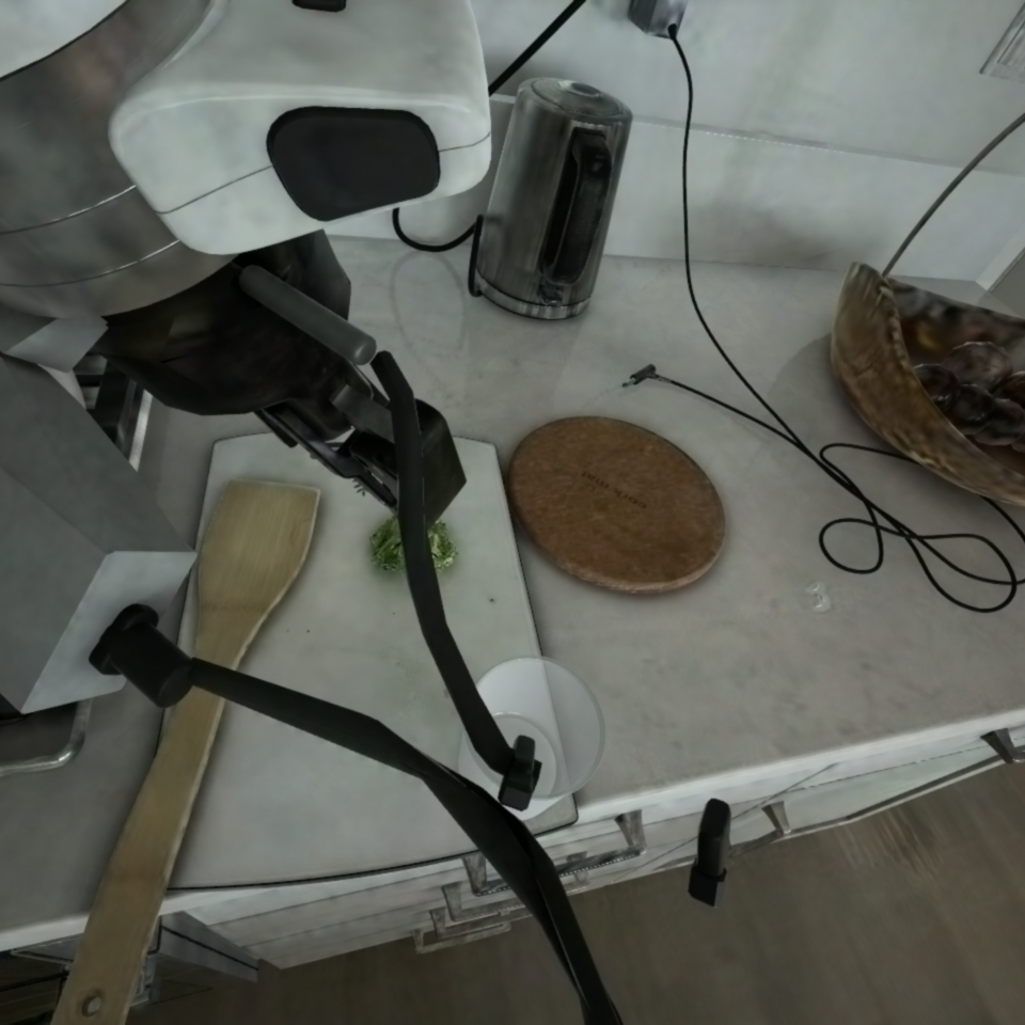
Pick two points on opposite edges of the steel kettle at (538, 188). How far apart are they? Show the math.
Real size ≈ 11.9 cm
Endpoints: (495, 179), (613, 206)
Size in the image = √((613 - 495)² + (206 - 179)²) = 121 px
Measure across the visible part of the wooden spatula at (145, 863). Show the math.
Real size ≈ 2.8 cm
Endpoints: (113, 852), (171, 872)
Size in the image = √((171 - 113)² + (872 - 852)²) = 61 px
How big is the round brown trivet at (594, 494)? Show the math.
Real size ≈ 18.1 cm
Endpoints: (512, 453), (718, 556)
Size in the image = √((718 - 512)² + (556 - 453)²) = 230 px
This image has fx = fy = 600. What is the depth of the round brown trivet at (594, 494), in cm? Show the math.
Depth = focal length · real size / size in the image = 600 · 18.1 / 230 = 47.2 cm
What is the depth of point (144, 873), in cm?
26.5
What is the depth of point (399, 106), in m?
0.110
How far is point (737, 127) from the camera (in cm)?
71.0
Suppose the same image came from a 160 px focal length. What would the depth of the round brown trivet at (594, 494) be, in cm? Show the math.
Depth = focal length · real size / size in the image = 160 · 18.1 / 230 = 12.6 cm
